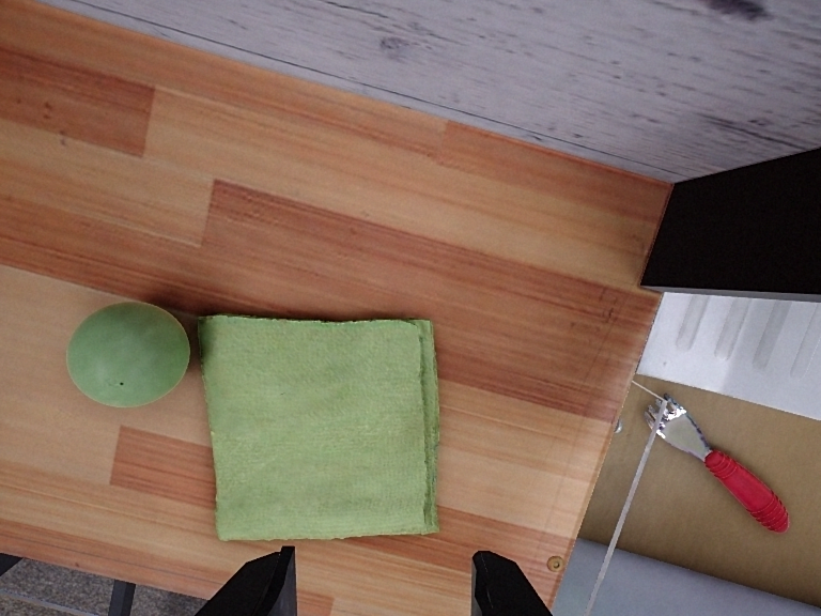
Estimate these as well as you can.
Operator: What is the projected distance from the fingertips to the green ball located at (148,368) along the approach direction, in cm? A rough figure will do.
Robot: 4 centimeters
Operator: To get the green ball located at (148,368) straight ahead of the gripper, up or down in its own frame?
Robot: up
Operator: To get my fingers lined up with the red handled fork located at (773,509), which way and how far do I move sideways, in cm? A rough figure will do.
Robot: 26 centimeters right
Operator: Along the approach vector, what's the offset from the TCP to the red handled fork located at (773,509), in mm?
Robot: 166 millimeters
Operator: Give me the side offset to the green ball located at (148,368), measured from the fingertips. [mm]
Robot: 89 millimeters left
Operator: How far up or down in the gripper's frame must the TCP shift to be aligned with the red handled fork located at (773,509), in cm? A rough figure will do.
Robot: 8 centimeters down
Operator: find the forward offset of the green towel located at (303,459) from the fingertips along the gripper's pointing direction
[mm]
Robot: 70 millimeters
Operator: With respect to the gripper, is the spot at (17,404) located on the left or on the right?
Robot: left
